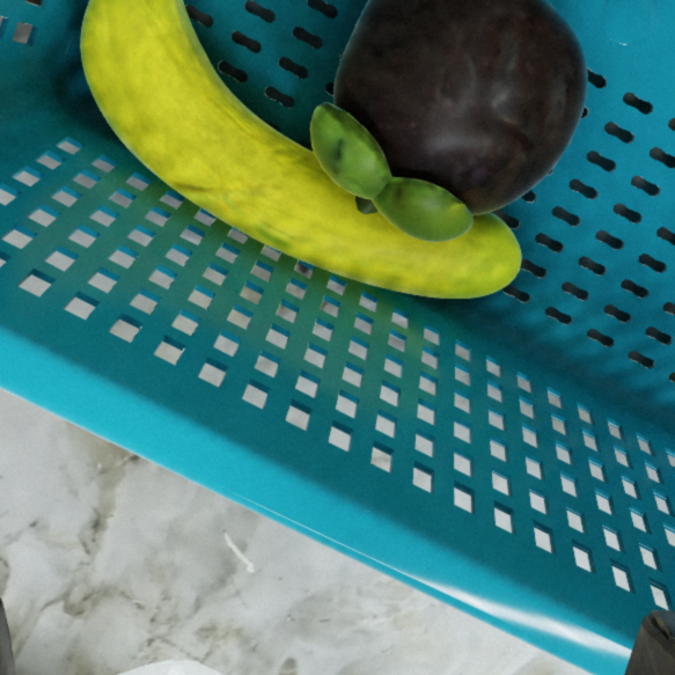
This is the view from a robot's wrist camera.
forward distance from the fingertips along the tool axis to the dark purple mangosteen at (491, 96): 5 inches
forward distance from the fingertips along the tool axis to the turquoise plastic basket at (52, 360): 3 inches
forward distance from the fingertips along the tool axis to the spot at (120, 466): 6 inches
forward distance from the fingertips along the tool axis to the spot at (610, 144): 7 inches
